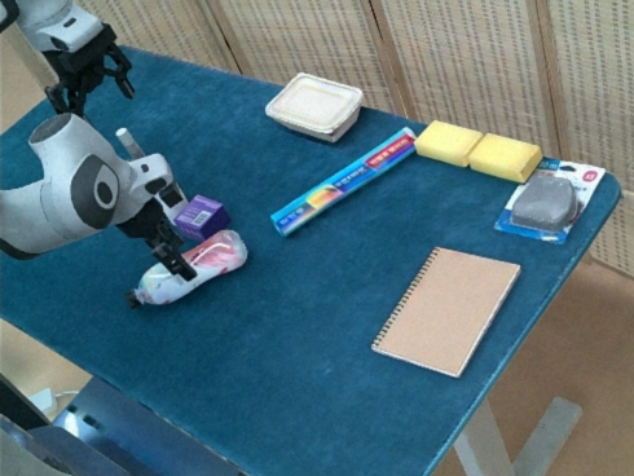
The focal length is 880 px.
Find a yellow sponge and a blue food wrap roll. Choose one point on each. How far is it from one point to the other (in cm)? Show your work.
Yellow sponge: at (505, 162), depth ≈ 146.5 cm
Blue food wrap roll: at (309, 206), depth ≈ 152.3 cm
Gap in the image plane ≈ 33.9 cm
Depth gap = 152.3 - 146.5 = 5.8 cm
Total distance = √(gap in the image plane² + depth gap²) = √(33.9² + 5.8²) = 34.4 cm
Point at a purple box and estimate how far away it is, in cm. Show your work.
Position in the image: (201, 210)
Opposite edges: (186, 236), (219, 203)
Size in pixels = √((219 - 186)² + (236 - 203)²) = 47 px
Actual size ≈ 8.9 cm
Depth = focal length · actual size / size in pixels = 880 · 8.9 / 47 = 166.6 cm
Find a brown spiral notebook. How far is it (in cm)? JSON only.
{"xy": [474, 291], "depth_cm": 133.1}
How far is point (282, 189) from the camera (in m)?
1.63
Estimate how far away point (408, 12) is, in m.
2.05
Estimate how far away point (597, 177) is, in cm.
143.1
